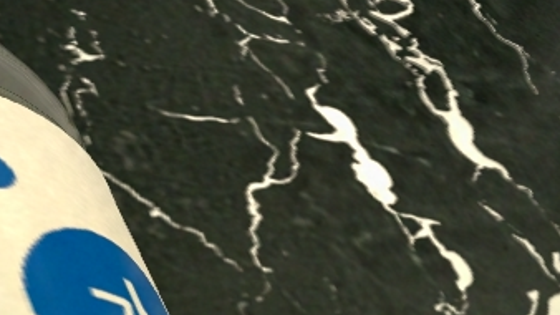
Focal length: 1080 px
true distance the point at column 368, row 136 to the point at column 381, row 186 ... 1.5 centimetres
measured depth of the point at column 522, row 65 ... 28.3 centimetres
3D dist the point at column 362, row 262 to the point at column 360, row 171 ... 2.6 centimetres
